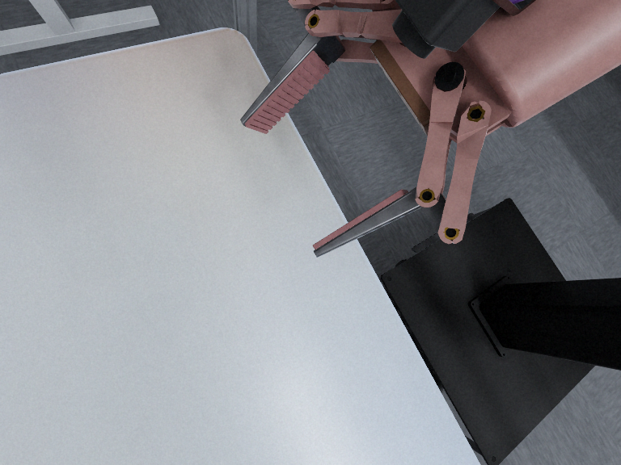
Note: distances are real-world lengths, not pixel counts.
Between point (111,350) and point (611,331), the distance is 800 mm.
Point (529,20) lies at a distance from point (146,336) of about 360 mm.
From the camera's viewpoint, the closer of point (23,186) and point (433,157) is point (433,157).
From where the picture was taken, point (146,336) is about 281 mm away.
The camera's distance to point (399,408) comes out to 312 mm.
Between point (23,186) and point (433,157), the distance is 407 mm.
